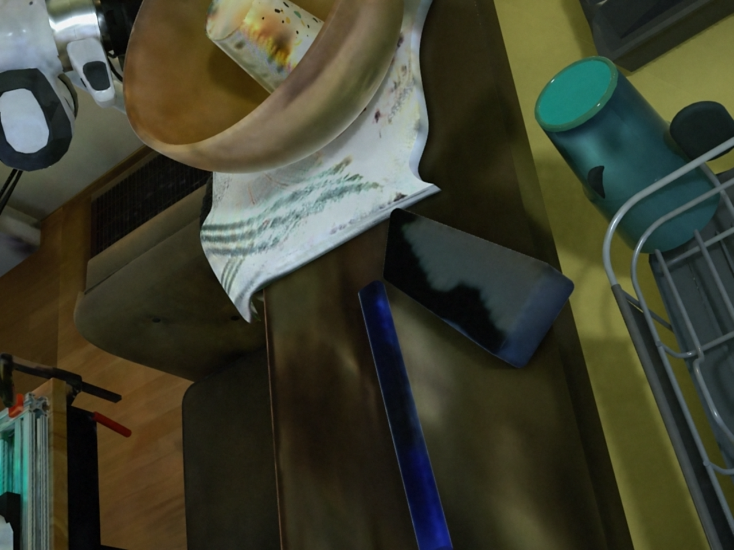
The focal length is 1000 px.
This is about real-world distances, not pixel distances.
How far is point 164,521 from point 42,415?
93.2cm

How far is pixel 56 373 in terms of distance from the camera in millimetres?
1701

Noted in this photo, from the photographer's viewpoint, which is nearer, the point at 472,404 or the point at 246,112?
the point at 472,404

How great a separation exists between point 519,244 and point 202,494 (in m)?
1.153

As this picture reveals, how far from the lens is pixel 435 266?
70.6 centimetres

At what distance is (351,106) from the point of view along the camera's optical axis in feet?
2.541

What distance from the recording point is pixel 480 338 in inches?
25.92

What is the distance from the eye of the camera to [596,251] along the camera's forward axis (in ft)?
2.837

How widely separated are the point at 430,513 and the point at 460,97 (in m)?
0.346

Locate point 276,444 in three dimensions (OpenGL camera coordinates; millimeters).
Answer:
(-72, -135, -796)

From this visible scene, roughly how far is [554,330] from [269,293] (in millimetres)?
288

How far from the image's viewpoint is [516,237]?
716mm

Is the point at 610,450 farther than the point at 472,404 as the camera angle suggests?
Yes

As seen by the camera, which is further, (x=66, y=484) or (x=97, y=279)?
(x=97, y=279)

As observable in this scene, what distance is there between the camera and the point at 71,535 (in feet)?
5.137

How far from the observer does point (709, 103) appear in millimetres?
670

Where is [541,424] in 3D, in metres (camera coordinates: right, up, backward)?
(0.113, -0.097, -0.649)
